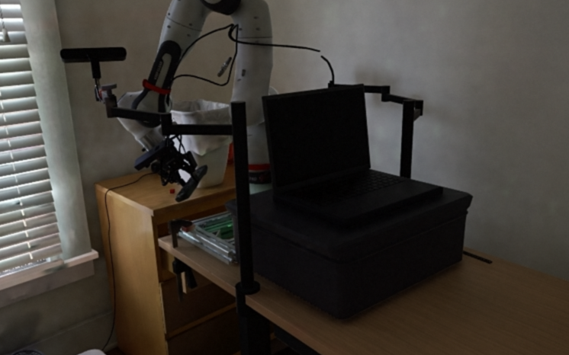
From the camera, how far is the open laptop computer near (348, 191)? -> About 1.26 metres.
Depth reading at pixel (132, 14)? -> About 2.02 metres.
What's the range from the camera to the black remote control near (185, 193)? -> About 1.60 metres.
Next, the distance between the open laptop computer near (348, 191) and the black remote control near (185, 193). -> About 0.58 metres.
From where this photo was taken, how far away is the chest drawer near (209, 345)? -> About 1.96 metres.
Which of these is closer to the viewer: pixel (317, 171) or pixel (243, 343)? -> Pixel (317, 171).
